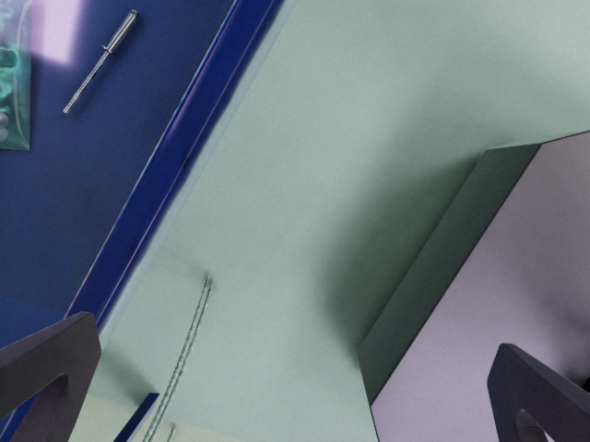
The metal rivet seen at (131,16) lies roughly 14 centimetres from the fingertips.
Pixel (218,139) lies roughly 12 centimetres from the fingertips.
Pixel (123,93) lies roughly 12 centimetres from the fingertips.
Pixel (225,43) lies roughly 12 centimetres from the fingertips.
